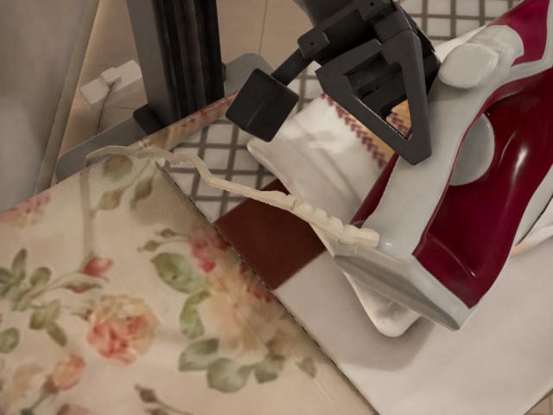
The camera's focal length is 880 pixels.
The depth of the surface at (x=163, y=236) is 0.717 metres.
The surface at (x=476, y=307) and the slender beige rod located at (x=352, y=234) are 0.115 metres apart.
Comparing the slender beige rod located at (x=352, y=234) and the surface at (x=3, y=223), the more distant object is the surface at (x=3, y=223).
